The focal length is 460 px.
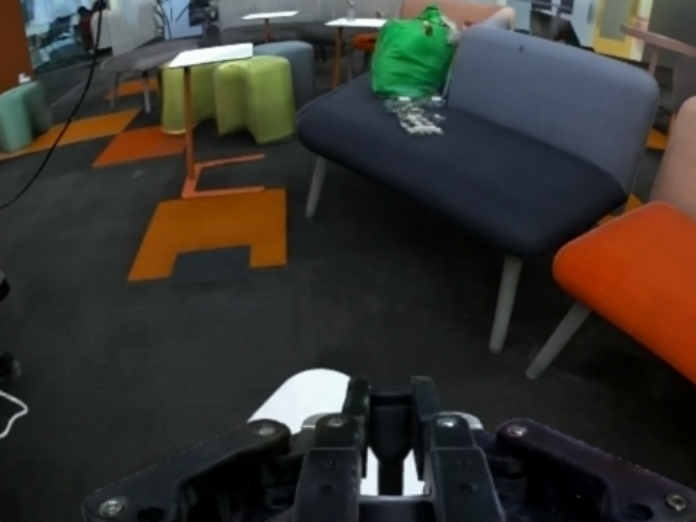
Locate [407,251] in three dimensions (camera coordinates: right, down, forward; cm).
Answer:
(22.1, -3.6, 170.4)

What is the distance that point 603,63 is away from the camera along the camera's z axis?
117.7 cm

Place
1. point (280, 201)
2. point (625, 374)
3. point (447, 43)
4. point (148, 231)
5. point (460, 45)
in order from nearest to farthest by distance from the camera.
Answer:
point (625, 374) < point (460, 45) < point (447, 43) < point (148, 231) < point (280, 201)

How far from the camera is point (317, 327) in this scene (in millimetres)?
1383

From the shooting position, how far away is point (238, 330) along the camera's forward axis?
1377mm

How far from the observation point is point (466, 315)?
4.641ft

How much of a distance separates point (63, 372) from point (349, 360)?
897 millimetres

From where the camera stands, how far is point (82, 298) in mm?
1517

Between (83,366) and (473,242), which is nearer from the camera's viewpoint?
(83,366)

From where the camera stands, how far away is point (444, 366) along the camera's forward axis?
49.01 inches

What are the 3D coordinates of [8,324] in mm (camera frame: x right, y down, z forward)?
(-1279, 200, 1405)

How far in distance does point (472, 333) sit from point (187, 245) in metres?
1.127

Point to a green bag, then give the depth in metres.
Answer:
(415, 59), 1.678 metres

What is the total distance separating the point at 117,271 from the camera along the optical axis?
1640 millimetres

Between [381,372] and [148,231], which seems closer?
[381,372]

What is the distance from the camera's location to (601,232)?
97.2cm

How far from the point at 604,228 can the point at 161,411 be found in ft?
4.016

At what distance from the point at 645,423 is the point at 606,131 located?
34.36 inches
